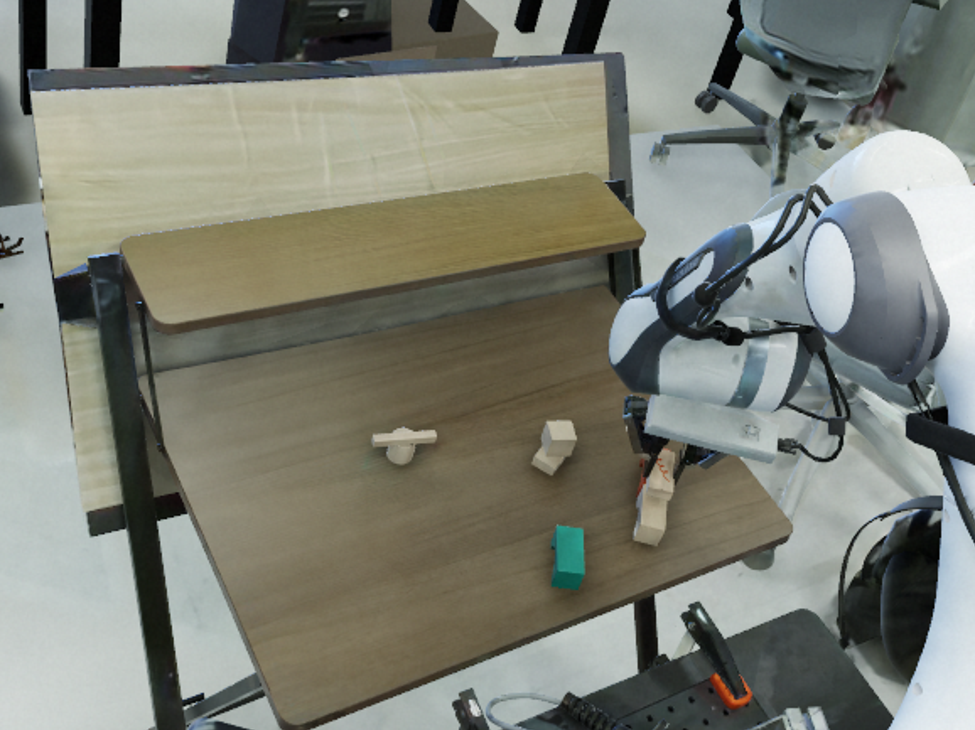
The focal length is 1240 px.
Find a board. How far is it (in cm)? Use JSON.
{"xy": [395, 137], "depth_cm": 153.7}
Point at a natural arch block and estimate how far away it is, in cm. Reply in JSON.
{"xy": [655, 513], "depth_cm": 139.1}
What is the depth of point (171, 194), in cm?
138.5
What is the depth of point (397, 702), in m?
1.922
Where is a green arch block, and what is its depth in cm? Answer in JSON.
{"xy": [564, 567], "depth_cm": 129.8}
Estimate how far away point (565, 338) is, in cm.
161.9
